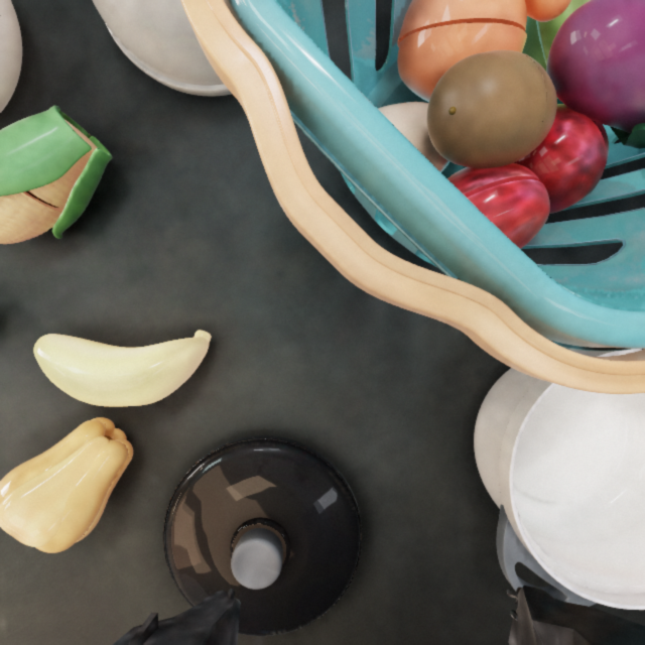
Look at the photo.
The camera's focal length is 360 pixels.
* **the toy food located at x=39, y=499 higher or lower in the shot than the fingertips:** higher
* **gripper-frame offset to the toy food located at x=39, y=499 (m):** 0.142 left, then 0.032 down, then 0.104 forward
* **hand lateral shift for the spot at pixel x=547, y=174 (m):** 0.097 right
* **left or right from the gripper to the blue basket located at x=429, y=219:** right
